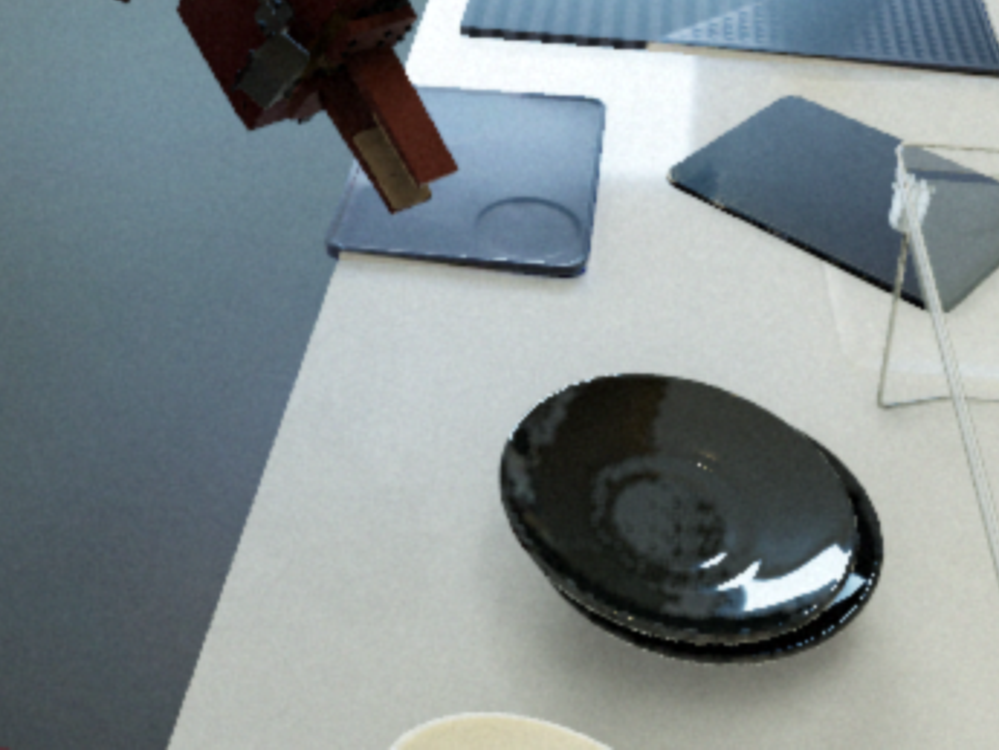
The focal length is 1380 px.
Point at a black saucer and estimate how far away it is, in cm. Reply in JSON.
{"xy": [702, 513], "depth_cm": 59.9}
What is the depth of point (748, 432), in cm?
62.8
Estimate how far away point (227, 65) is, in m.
0.670
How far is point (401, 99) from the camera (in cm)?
61.9
